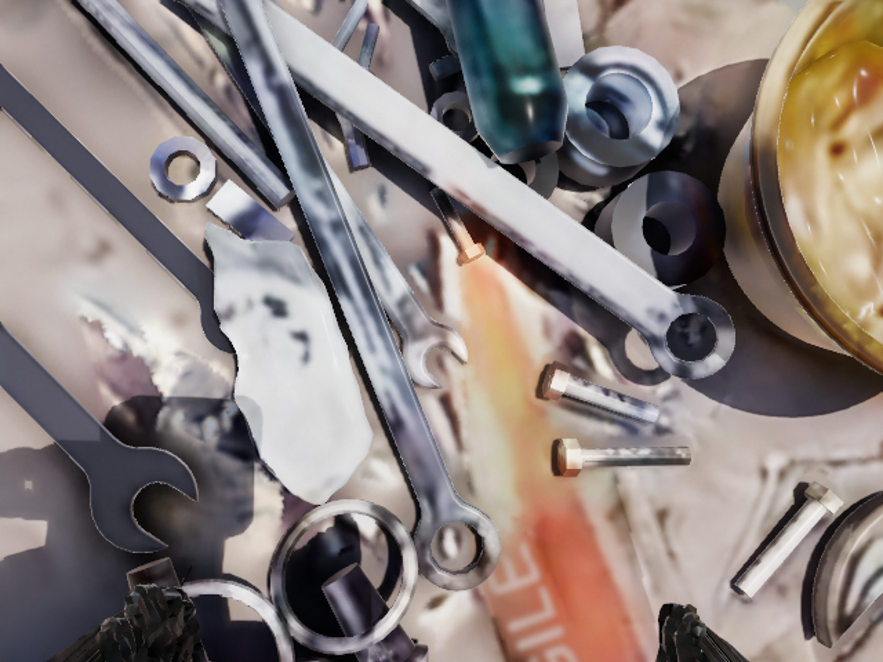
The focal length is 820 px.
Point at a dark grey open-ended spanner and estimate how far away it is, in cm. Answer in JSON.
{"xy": [120, 466], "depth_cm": 24.2}
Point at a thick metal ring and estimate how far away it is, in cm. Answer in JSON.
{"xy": [687, 197], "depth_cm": 24.6}
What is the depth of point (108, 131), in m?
0.257
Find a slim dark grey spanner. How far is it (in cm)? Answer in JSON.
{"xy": [69, 144], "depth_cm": 25.2}
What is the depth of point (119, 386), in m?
0.252
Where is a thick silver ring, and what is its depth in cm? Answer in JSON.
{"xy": [622, 82], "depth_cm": 25.1}
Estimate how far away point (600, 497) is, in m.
0.259
